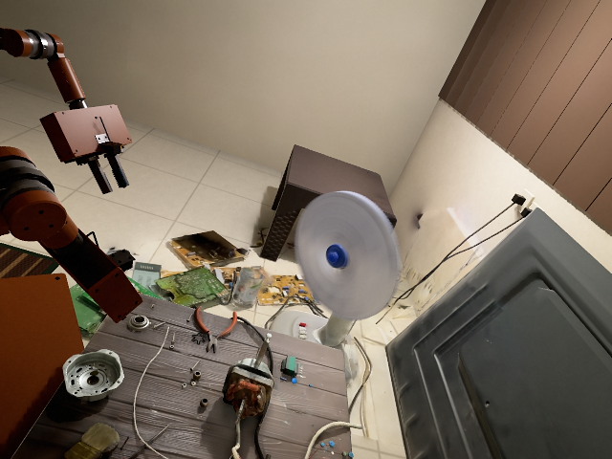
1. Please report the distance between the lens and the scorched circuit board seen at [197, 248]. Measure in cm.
Approx. 178.2 centimetres
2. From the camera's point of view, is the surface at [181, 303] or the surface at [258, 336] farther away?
The surface at [181, 303]
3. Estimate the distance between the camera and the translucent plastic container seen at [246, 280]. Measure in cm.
Approx. 157.2 centimetres
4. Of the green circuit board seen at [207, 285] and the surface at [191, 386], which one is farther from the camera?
The green circuit board seen at [207, 285]
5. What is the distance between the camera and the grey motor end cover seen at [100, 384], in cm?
Approx. 70.7 centimetres
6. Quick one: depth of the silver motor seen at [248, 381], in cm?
Approx. 72.7 centimetres
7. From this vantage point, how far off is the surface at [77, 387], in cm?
Approx. 68.7 centimetres
